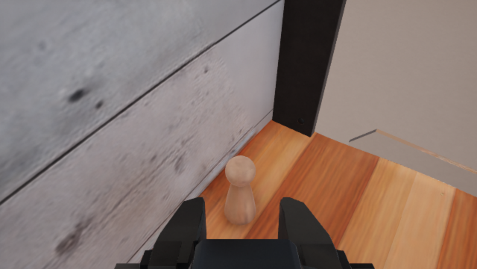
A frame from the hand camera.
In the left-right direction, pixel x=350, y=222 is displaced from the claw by 82 mm to the right.
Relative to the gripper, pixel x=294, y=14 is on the right.
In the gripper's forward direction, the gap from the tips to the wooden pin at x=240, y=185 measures 45 mm.
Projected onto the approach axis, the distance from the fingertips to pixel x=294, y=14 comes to 113 mm.
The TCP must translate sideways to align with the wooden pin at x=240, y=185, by 1 mm to the left.
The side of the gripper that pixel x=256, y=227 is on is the right.
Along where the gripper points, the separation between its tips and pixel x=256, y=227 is 62 mm.
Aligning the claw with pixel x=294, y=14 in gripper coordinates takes 38 mm to the right and 91 mm up.
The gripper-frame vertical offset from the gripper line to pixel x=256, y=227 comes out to 55 mm down.
